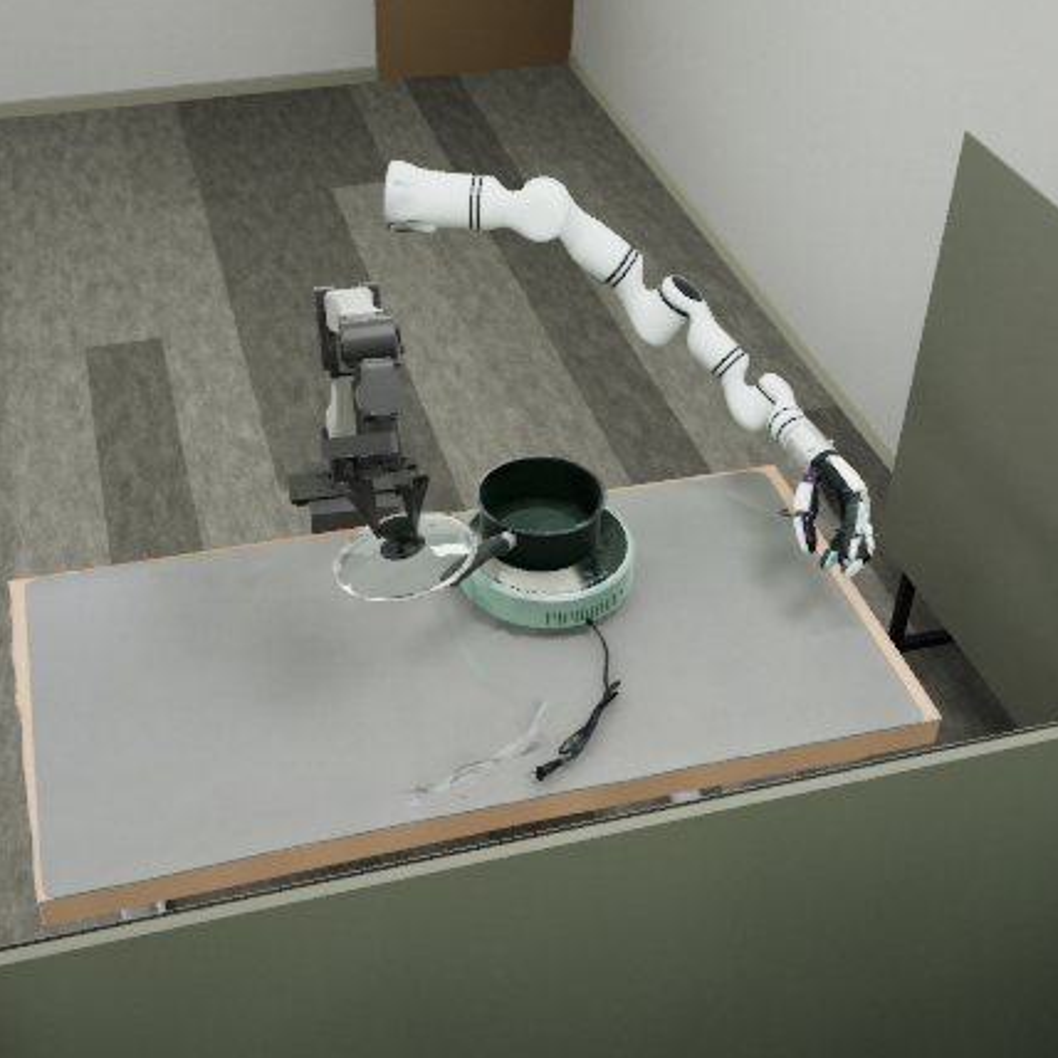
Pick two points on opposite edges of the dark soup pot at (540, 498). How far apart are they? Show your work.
True span ≈ 17.4 cm
Edge pixels: (479, 514), (595, 545)
Span in pixels = √((595 − 479)² + (545 − 514)²) = 120 px
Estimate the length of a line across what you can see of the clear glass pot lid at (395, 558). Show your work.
True span ≈ 19.1 cm
Edge pixels: (334, 564), (476, 551)
Span in pixels = √((476 − 334)² + (564 − 551)²) = 143 px
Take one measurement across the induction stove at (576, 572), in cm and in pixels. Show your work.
True span ≈ 23.9 cm
Edge pixels: (488, 612), (634, 547)
Span in pixels = √((634 − 488)² + (612 − 547)²) = 160 px
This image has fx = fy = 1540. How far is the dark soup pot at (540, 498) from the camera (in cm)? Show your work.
Depth = focal length × true span / span in pixels = 1540 × 17.4 / 120 = 223.3 cm
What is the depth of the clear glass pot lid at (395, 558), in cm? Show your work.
Depth = focal length × true span / span in pixels = 1540 × 19.1 / 143 = 205.7 cm
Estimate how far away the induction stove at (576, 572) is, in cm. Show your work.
Depth = focal length × true span / span in pixels = 1540 × 23.9 / 160 = 230.0 cm
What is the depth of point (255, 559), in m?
2.368
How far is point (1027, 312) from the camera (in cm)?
261.5
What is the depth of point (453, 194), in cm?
236.2
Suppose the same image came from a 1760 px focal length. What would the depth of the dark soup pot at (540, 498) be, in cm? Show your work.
Depth = focal length × true span / span in pixels = 1760 × 17.4 / 120 = 255.2 cm
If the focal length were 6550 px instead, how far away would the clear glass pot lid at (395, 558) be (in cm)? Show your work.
Depth = focal length × true span / span in pixels = 6550 × 19.1 / 143 = 874.9 cm
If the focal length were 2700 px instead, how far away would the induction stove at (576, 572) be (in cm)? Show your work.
Depth = focal length × true span / span in pixels = 2700 × 23.9 / 160 = 403.3 cm
